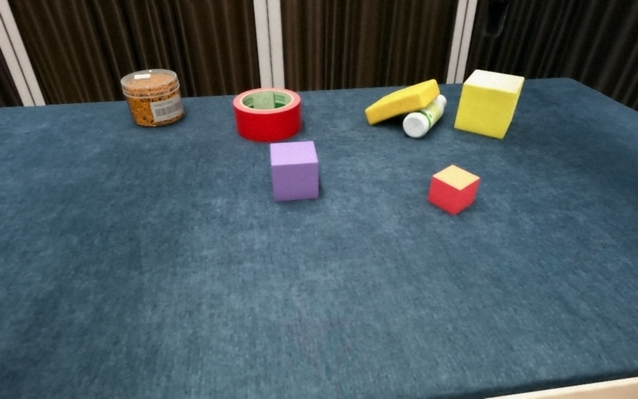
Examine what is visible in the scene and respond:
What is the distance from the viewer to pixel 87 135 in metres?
0.590

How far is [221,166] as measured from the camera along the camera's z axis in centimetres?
51.7

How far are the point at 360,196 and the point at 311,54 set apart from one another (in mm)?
631

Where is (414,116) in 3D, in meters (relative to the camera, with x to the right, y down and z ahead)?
(0.138, -0.119, 0.558)

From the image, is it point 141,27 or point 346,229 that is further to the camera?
point 141,27

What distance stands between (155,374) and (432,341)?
210 mm

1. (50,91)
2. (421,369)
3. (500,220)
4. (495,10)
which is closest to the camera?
(421,369)

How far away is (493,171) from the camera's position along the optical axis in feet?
1.652

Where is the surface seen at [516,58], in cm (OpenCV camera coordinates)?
(49.2, -35.0, 96.5)

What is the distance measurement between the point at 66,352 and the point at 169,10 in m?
0.804

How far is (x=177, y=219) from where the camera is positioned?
42.7 centimetres

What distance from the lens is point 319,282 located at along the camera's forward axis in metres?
0.353

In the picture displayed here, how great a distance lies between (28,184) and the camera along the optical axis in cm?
48.3

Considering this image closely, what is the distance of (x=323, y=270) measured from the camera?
0.365m

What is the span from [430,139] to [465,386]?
1.238ft

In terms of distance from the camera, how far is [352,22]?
37.60 inches

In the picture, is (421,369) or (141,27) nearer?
(421,369)

